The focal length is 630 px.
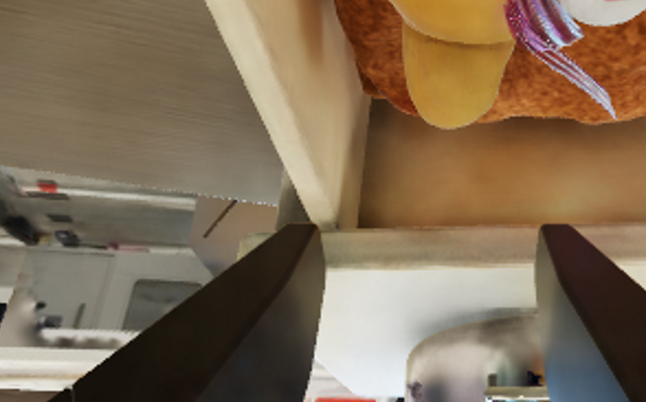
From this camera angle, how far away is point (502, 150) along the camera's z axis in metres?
0.17

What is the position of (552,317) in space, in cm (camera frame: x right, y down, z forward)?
(2.7, 1.3, 7.0)

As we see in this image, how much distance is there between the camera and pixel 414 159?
17.0cm

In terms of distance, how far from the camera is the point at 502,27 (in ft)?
0.31

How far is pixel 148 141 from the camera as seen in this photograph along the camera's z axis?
32.4cm

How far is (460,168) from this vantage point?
0.17 metres

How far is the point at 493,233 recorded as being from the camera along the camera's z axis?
0.426 ft

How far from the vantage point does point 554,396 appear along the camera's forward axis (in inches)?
2.84

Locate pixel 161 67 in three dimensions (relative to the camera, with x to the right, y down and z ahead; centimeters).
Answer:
(-6.1, -5.5, 26.8)

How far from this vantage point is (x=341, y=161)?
0.15 metres

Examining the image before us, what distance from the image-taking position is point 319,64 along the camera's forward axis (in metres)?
0.13

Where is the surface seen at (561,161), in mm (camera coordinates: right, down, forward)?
(64, -10, 158)
